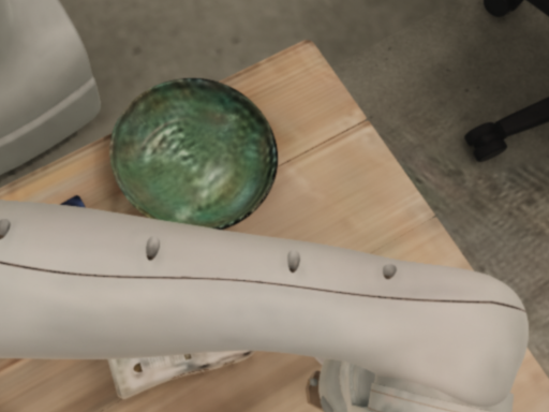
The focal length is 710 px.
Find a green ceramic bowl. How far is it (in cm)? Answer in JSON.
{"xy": [166, 167], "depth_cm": 89.2}
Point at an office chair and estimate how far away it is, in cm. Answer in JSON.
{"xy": [481, 135], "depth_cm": 137.0}
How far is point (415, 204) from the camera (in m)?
0.901
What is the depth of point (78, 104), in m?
1.253
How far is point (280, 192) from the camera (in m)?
0.898
